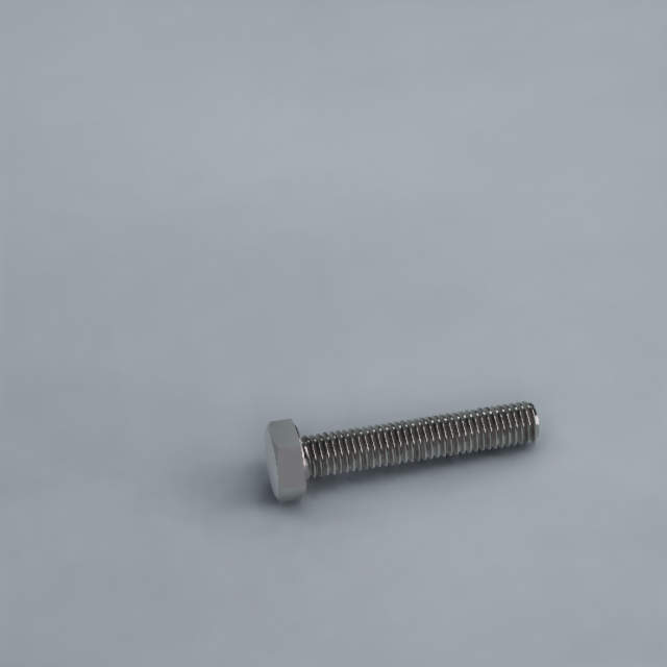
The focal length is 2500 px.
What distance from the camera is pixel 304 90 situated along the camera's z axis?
0.69 m

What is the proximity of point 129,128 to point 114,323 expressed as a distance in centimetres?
8.4

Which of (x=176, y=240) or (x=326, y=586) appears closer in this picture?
(x=326, y=586)

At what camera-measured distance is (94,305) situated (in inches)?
24.39

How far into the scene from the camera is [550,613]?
0.53 m

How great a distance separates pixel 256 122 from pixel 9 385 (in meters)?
0.12

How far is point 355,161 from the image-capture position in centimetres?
66.0

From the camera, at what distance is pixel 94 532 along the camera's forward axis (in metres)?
0.56

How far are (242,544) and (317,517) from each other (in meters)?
0.02

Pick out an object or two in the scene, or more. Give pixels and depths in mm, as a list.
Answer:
- small silver bolt (343, 449): 555 mm

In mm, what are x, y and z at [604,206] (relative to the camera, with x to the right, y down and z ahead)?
(69, -32, 637)

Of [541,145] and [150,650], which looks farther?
[541,145]

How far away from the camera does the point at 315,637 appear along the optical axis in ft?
1.73

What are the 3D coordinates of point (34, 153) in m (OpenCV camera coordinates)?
(-0.080, -0.048, 0.672)

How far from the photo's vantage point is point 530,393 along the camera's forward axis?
0.58 metres

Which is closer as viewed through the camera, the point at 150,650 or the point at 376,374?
the point at 150,650

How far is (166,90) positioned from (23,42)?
0.169 ft

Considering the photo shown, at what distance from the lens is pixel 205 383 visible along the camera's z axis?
594 millimetres
